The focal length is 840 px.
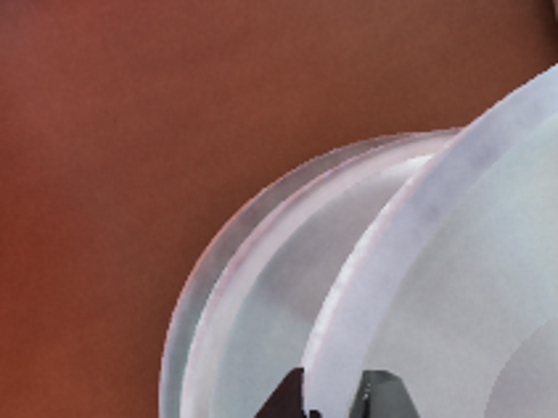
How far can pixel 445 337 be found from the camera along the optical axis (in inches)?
4.93

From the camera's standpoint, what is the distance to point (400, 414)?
7.9 centimetres

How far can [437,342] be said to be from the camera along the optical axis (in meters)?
0.125

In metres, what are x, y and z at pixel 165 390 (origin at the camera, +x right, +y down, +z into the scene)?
(-0.022, 0.036, 0.165)

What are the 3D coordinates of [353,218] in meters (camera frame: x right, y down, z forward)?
(0.017, 0.002, 0.193)

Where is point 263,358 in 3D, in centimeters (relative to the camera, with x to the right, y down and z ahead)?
(-0.4, 3.4, 19.1)

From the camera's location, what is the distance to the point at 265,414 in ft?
0.258

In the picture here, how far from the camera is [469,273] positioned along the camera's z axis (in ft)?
0.410

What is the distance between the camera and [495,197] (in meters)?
0.122

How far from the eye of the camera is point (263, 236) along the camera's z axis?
0.148 meters

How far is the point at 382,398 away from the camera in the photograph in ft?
0.272

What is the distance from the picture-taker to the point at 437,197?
81 millimetres
